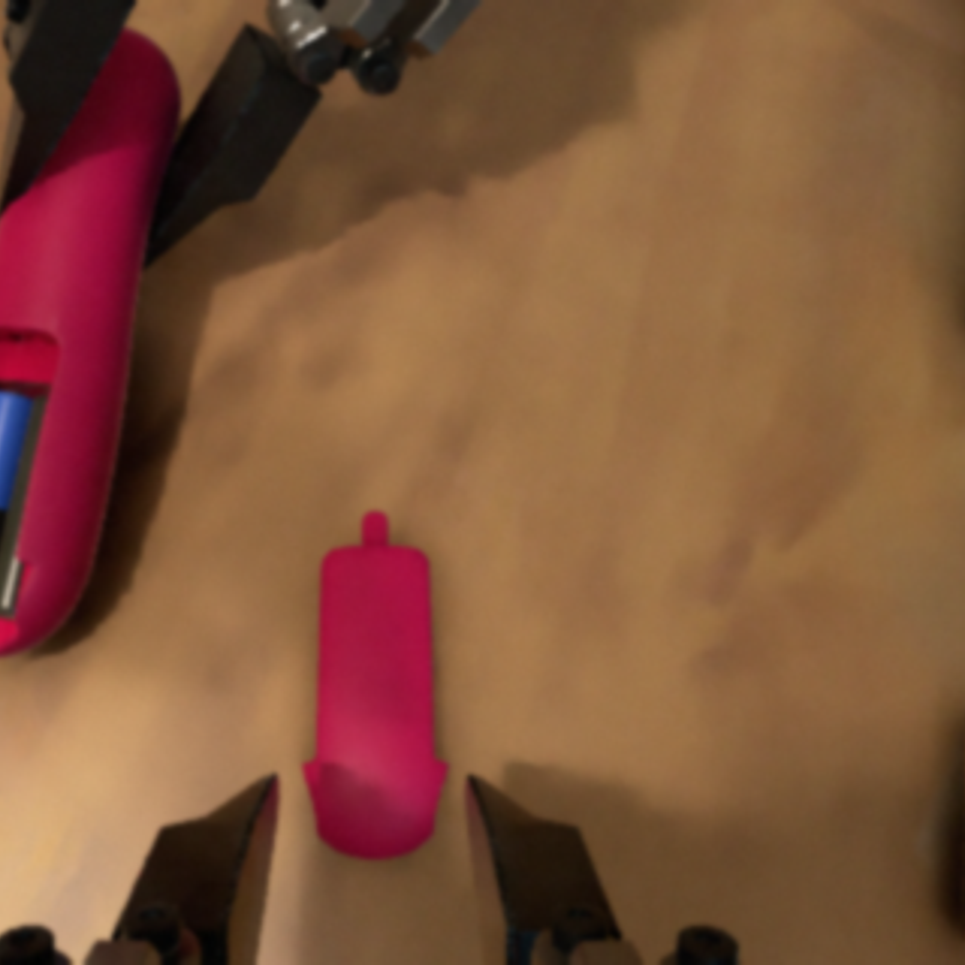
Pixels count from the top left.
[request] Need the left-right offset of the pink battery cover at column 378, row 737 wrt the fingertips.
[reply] right by 1 mm
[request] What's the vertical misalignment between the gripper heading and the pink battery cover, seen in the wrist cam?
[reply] up by 1 mm
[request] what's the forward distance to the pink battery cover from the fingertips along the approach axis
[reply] roughly 22 mm
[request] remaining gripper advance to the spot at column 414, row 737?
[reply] roughly 23 mm
